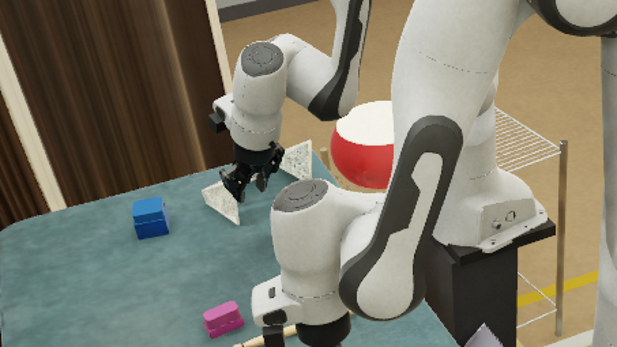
Which is nearer in depth, the purple toy block at (219, 321) or the blue toy block at (149, 222)? -> purple toy block
Does the width of the blue toy block at (149, 222) exceed 0.16 metres? -> No
What's the camera depth reading for the white mesh wedge at (213, 192) in metres? Number only. -> 1.72
Taking depth into account, what's the distance between the purple toy block at (219, 321) and the white mesh wedge at (213, 192) in metres? Number only. -> 0.41
